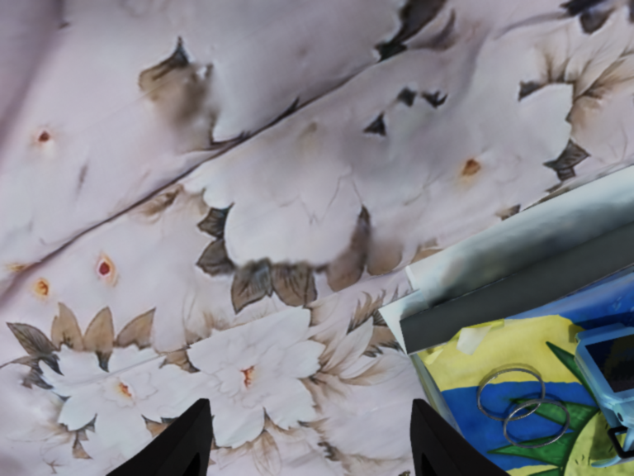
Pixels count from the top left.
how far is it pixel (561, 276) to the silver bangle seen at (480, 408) About 0.112 metres.
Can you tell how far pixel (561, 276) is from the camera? It's about 0.258 metres away.
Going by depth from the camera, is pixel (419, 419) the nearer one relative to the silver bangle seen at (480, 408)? yes
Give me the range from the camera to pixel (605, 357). Roughly 0.266 metres from the viewpoint.
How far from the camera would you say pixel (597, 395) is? Roughly 0.263 metres from the viewpoint.
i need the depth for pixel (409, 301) Roughly 0.294 metres.
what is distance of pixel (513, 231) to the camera About 0.274 metres.
